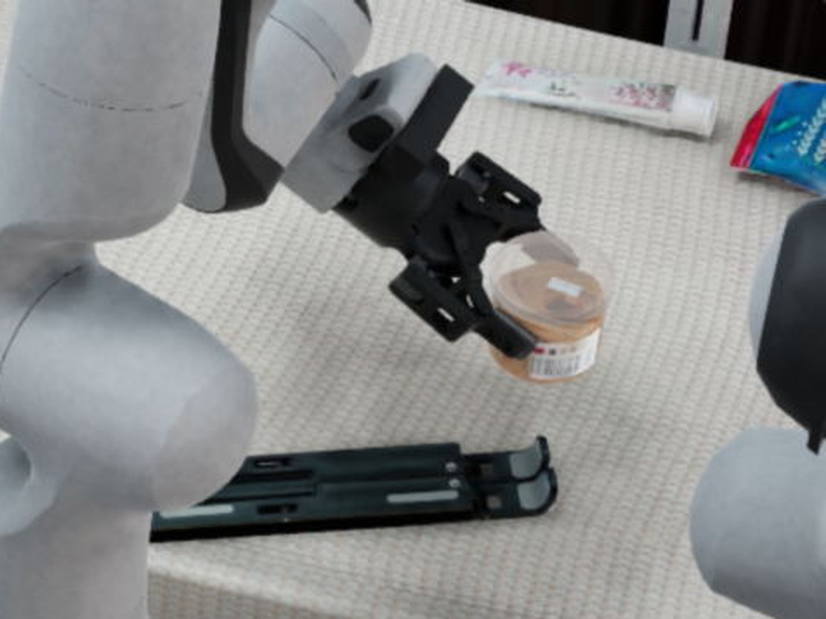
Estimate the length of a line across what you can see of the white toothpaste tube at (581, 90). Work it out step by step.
Physical size ≈ 15.3 cm
Opposite edges: (485, 73), (672, 107)
Apparent size = sqrt((672 - 485)^2 + (107 - 73)^2) = 190 px
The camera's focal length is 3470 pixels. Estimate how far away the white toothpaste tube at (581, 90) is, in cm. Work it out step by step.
Distance from the camera = focal length * physical size / apparent size = 3470 * 15.3 / 190 = 279.4 cm
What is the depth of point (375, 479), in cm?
236.2
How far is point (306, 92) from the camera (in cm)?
220.1
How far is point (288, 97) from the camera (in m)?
2.19
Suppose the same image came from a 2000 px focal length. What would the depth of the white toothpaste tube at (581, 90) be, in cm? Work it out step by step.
Distance from the camera = focal length * physical size / apparent size = 2000 * 15.3 / 190 = 161.1 cm
